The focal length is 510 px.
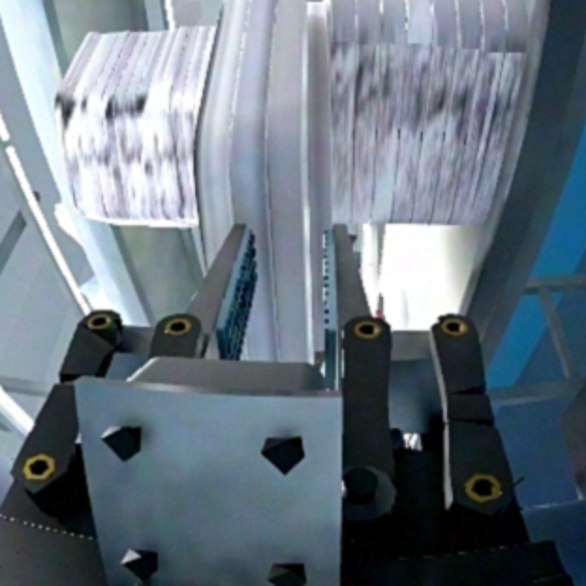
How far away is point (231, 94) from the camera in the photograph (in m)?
0.176

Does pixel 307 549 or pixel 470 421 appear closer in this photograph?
pixel 307 549

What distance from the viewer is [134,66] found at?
0.526 m

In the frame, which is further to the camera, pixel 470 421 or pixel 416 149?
pixel 416 149

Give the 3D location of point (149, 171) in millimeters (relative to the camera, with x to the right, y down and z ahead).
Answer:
(-160, -129, 542)

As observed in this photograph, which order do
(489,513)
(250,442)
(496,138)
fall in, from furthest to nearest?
(496,138)
(489,513)
(250,442)

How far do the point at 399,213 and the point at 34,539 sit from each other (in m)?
0.278

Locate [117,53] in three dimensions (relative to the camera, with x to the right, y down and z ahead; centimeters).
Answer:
(-21.2, -27.3, 53.4)

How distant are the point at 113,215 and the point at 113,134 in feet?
0.325

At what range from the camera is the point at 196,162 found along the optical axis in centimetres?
17.0

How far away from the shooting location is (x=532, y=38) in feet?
0.689

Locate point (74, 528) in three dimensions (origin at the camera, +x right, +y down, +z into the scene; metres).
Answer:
(-0.037, 0.041, 0.077)

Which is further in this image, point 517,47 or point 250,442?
point 517,47

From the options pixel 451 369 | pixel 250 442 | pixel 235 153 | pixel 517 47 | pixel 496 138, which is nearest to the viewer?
pixel 250 442

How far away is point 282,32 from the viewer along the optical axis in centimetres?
19.1

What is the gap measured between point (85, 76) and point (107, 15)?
367 mm

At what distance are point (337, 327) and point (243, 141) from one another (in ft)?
0.258

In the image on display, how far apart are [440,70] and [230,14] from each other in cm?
10.9

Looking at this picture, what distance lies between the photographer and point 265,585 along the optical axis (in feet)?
0.171

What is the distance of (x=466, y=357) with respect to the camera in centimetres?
10.6

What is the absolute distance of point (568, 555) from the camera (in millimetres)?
435

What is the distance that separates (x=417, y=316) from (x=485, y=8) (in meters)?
0.396

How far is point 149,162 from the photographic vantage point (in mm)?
536
